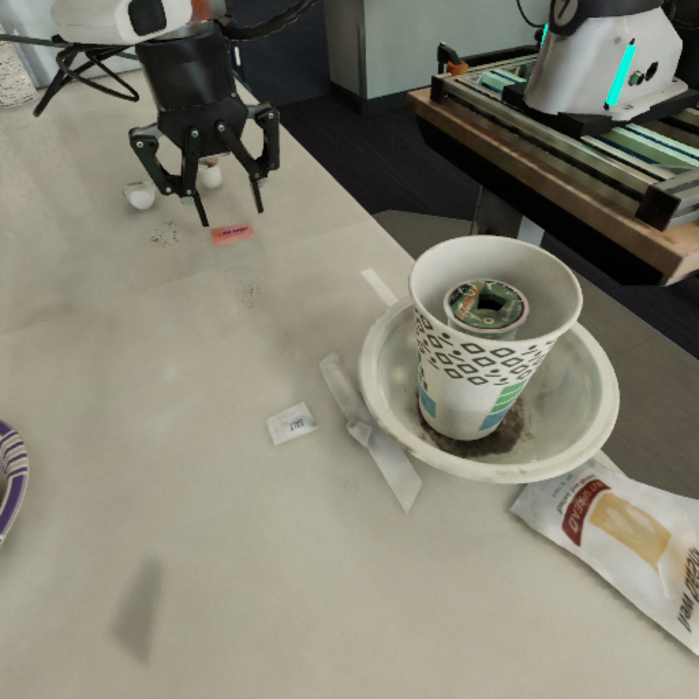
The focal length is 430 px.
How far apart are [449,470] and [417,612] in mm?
81

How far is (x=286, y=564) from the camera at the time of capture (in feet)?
0.828

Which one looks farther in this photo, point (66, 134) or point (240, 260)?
point (66, 134)

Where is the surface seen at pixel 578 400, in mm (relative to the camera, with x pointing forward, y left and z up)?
(274, -147, -33)

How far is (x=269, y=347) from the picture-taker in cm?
37.0

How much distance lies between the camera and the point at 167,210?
0.537 m

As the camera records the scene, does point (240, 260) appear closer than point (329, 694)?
No

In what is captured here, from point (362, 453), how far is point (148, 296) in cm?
27.6

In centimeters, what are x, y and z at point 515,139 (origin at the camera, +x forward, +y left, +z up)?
(63.3, -24.6, 31.1)

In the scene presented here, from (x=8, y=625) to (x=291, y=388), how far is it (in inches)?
8.48

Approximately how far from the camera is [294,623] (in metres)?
0.232

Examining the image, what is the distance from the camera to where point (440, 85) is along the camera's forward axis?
750 mm

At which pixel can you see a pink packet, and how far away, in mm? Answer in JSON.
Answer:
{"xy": [242, 234], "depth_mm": 487}

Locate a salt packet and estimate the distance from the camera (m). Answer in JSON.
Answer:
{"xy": [296, 423], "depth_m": 0.312}

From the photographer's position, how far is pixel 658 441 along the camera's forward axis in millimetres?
1212

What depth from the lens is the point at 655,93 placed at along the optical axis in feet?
1.916

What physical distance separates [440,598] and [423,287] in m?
0.177

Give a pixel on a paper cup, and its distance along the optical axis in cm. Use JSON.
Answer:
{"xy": [470, 408], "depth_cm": 25.6}

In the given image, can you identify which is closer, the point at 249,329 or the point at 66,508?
the point at 66,508

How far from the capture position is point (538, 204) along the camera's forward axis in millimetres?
616
